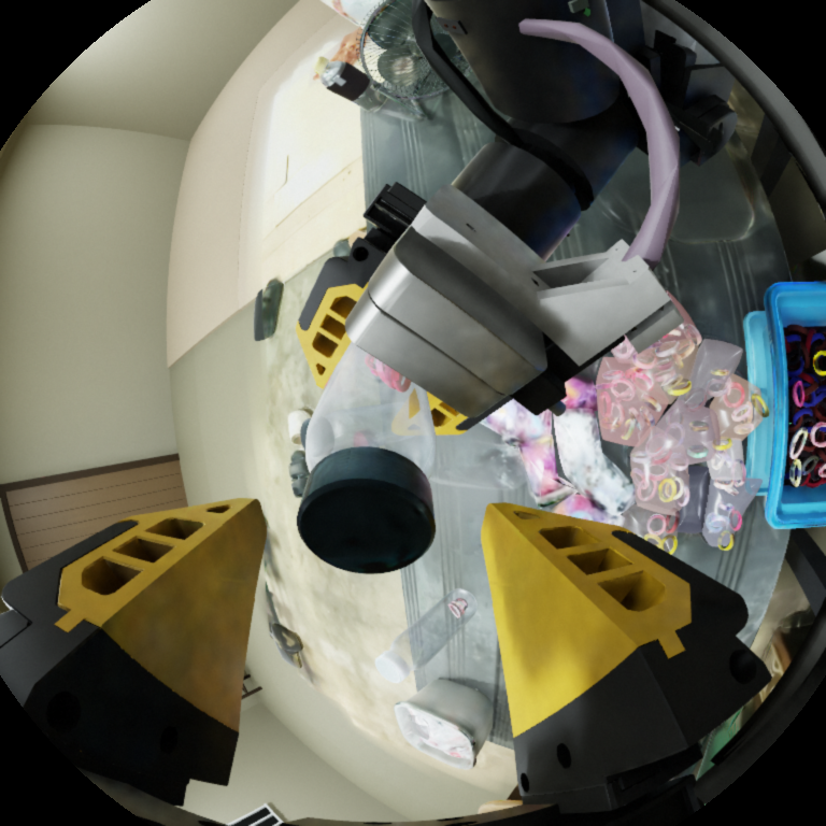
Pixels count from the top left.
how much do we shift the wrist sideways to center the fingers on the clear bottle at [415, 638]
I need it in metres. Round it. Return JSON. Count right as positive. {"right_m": 0.02}
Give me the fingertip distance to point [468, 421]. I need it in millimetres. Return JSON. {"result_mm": 86}
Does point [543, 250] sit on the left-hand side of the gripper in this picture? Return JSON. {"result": false}
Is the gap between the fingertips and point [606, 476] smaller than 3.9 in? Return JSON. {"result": false}
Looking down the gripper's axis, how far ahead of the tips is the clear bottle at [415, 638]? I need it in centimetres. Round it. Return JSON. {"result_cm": 10}
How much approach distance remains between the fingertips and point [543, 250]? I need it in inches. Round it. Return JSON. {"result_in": 3}
